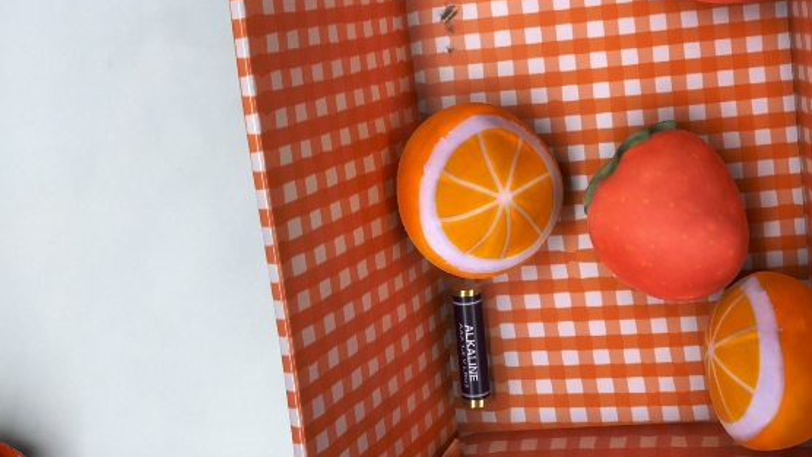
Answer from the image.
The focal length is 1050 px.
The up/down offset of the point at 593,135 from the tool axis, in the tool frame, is 4 in down.
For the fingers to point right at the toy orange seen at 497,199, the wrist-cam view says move down.
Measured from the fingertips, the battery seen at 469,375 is 12 in away.
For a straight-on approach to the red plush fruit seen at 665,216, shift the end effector 3 in right and 5 in down.
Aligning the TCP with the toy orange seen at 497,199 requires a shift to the right.
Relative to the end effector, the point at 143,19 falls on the left.
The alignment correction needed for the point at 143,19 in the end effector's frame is 4 in left and 3 in down.
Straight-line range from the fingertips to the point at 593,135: 11 in.
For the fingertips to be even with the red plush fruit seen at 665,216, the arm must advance 8 in.
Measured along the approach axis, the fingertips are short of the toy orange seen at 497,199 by 8 in.
